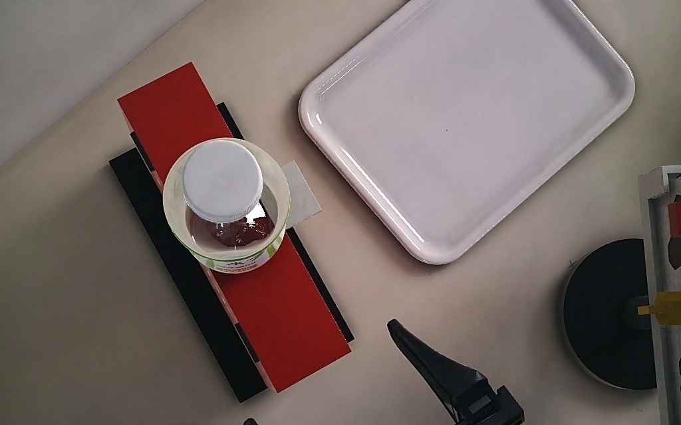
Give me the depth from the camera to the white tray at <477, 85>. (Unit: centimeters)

102.0cm.

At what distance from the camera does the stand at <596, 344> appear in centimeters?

98.5cm.

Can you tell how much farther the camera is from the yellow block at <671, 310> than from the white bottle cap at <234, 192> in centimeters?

28.9cm.

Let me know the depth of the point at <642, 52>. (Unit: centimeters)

104.3cm.

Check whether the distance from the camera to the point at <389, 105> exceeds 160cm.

No.

